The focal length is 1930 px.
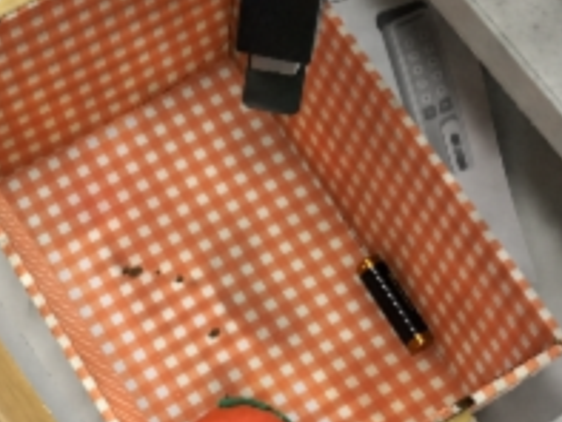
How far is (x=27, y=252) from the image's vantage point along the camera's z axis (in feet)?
2.786

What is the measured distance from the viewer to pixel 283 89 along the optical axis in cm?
71.3

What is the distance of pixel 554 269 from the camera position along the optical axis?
3.045 feet

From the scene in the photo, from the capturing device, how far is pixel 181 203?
3.030 feet

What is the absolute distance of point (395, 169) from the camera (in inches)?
33.90

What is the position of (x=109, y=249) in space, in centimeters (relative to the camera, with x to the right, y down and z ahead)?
(-7.9, 1.8, 91.4)

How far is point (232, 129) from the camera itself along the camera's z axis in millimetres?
939

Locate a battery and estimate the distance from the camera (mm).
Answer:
(372, 280), 894 mm

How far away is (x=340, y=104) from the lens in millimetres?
881

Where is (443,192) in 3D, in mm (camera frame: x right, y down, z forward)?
(70, -8, 833)

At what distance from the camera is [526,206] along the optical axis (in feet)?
3.092
